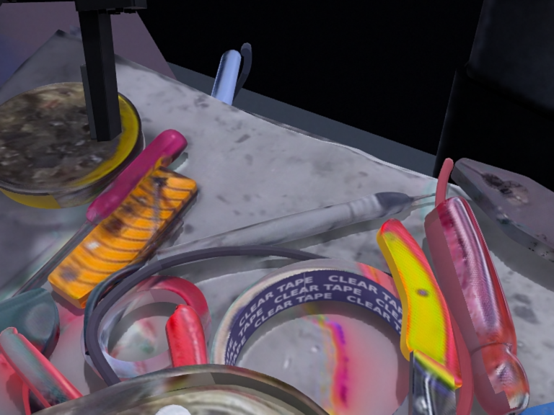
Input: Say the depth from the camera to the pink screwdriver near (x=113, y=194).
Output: ~38 cm.
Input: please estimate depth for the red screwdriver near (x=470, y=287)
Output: ~32 cm.
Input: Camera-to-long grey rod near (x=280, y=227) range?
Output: ~36 cm.
